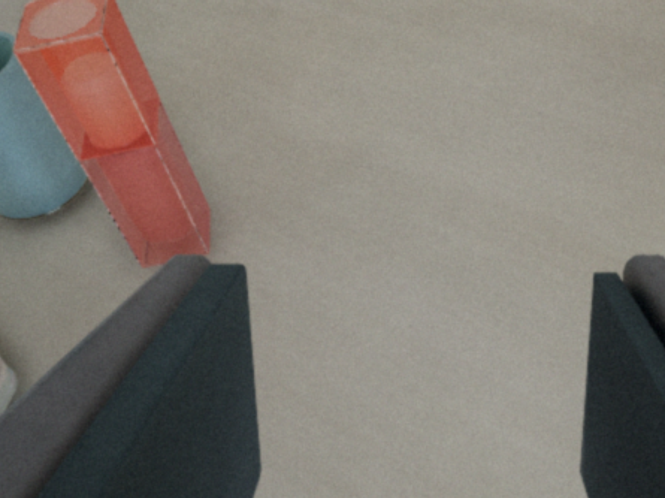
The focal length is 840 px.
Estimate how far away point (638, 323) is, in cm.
6.3
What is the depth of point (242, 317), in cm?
7.3
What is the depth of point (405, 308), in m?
0.220
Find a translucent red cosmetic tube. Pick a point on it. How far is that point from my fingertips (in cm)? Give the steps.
Where the fingertips would meet: at (417, 371), depth ≈ 7.8 cm
Translucent red cosmetic tube: at (84, 56), depth ≈ 18.8 cm
Ahead = object depth − fingertip depth = 18.8 − 7.8 = 11.0 cm
Right of the fingertips ≈ -7.4 cm
Down from the fingertips ≈ -5.7 cm
Distance = √(ahead² + right² + down²) = √(11.0² + (-7.4)² + (-5.7)²) = 14.4 cm
